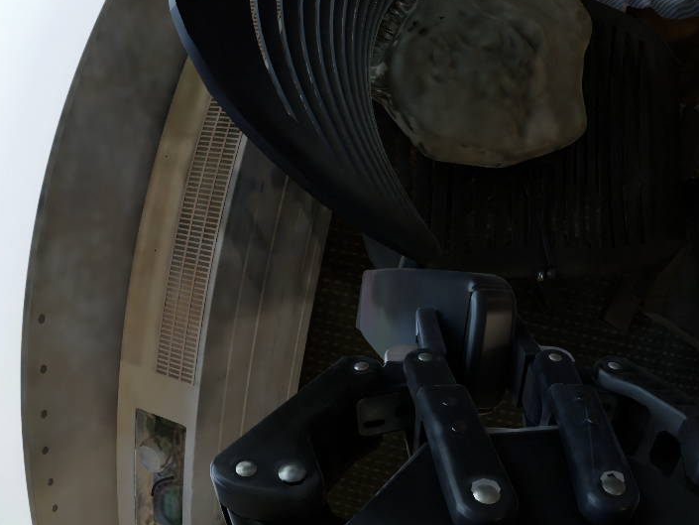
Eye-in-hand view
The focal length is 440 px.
Of the two, the black chair near x=221, y=21 and the spot at x=152, y=134, which one is farther back? Answer in a sentence.
In terms of distance to the camera, between the black chair near x=221, y=21 and the spot at x=152, y=134 the larger belongs to the spot at x=152, y=134.

From where the camera is, is the spot at x=310, y=345 the more distant one compared to the spot at x=191, y=382? Write 1 for yes and 0 for no.
1

What's the depth to the spot at x=94, y=388, in centimeters? Tell me briefly.
The depth of the spot at x=94, y=388 is 44.1 cm.

Which one is farther, camera-wise: the spot at x=282, y=270 or the spot at x=73, y=395? Answer in a sentence.
Between the spot at x=73, y=395 and the spot at x=282, y=270, the one that lies farther from the camera is the spot at x=282, y=270.

Are the camera and the spot at x=441, y=449 less than 6 cm apart? Write 1 for yes and 0 for no.
0

